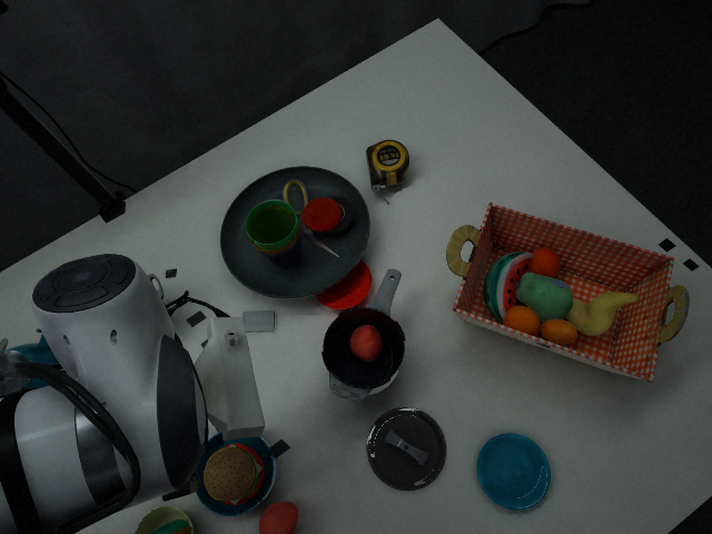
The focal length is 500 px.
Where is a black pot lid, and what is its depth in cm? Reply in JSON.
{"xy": [407, 437], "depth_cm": 71.0}
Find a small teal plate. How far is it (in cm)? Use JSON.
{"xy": [520, 468], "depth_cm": 69.1}
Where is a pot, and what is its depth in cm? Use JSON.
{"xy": [354, 372], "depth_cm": 75.3}
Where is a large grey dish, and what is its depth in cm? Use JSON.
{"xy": [267, 283], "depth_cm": 81.1}
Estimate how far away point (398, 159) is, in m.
0.844
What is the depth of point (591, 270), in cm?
76.9
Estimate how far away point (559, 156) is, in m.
0.879
